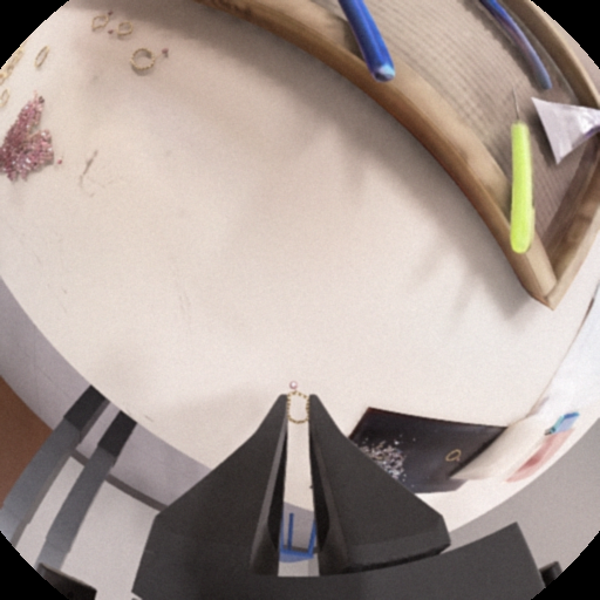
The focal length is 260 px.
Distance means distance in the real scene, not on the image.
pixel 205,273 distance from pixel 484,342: 15.9 cm
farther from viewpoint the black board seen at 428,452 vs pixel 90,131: The black board seen at 428,452
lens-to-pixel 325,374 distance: 13.4 cm
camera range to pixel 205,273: 11.4 cm
